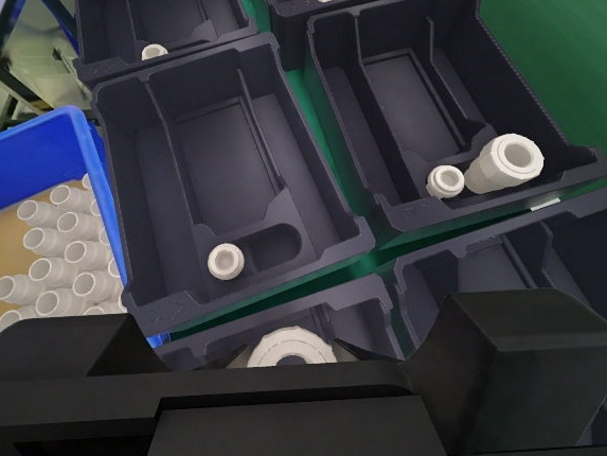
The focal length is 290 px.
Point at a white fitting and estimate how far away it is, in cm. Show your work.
Location: (501, 165)
Edge pixels: (492, 140), (510, 186)
Size in the image = sqrt((510 - 492)^2 + (186 - 140)^2) = 49 px
True size: about 4.3 cm
Depth = focal length * true size / size in the image = 290 * 4.3 / 49 = 25.4 cm
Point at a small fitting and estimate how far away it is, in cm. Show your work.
Location: (447, 175)
Edge pixels: (444, 165), (444, 196)
Size in the image = 196 - 165 = 31 px
True size: about 3.0 cm
Depth = focal length * true size / size in the image = 290 * 3.0 / 31 = 28.1 cm
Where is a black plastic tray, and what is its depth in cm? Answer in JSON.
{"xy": [199, 169], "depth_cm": 34.3}
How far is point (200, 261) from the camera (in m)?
0.263
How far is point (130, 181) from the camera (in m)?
0.305
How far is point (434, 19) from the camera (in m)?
0.345
